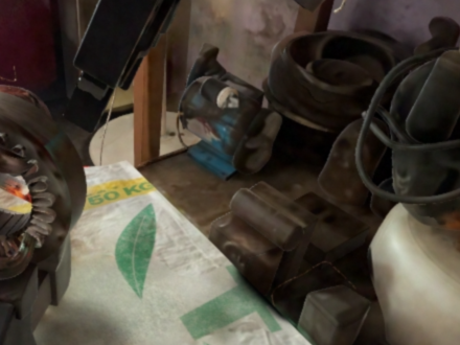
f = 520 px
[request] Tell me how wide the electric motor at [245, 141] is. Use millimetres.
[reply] about 215 millimetres
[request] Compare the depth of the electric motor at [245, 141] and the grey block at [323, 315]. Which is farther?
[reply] the electric motor
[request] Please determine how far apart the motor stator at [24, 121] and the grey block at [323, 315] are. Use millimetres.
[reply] about 453 millimetres
